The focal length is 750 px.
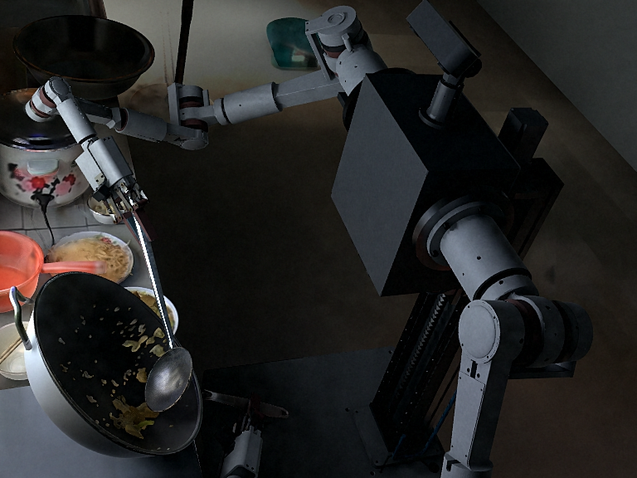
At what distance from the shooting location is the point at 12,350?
141.9 cm

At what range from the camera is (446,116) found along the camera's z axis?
3.906 ft

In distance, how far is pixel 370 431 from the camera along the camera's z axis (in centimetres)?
191.4

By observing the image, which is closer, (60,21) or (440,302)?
(440,302)

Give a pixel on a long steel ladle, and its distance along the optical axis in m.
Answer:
[163, 388], 1.328 m

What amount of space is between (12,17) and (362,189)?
1978 millimetres

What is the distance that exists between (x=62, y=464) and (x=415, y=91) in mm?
854

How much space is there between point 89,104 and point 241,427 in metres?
0.691

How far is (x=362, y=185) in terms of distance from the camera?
4.313 feet

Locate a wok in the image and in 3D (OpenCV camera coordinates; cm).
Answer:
(101, 350), at (-39.4, 20.3, 136.1)

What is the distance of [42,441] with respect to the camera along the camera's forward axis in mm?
1259

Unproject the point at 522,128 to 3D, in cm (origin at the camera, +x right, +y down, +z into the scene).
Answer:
(34.5, -18.7, 126.3)

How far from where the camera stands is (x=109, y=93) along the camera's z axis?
2.139m

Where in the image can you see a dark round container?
(69, 50)

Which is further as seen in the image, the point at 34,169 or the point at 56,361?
the point at 34,169

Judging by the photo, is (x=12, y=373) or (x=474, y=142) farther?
(x=12, y=373)

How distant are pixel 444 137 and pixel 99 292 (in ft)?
2.184

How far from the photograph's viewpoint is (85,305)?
1.338m

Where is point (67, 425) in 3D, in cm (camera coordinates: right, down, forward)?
(-37.1, 27.5, 110.6)

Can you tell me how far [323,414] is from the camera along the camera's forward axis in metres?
1.941
